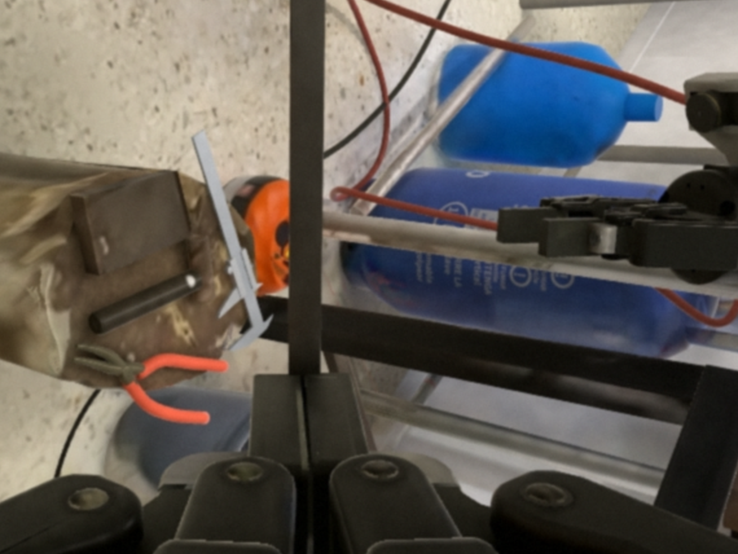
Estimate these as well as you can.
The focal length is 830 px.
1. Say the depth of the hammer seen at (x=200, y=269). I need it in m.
0.754 m
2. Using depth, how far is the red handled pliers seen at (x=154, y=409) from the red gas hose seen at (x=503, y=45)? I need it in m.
0.744 m
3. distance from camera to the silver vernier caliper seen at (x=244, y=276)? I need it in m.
0.827 m
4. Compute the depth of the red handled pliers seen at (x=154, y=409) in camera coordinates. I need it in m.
0.740 m
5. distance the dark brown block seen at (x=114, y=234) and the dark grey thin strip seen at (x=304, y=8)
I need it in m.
0.565 m
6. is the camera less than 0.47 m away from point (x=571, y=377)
Nope
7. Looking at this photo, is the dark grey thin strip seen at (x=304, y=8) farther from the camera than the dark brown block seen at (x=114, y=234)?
Nope
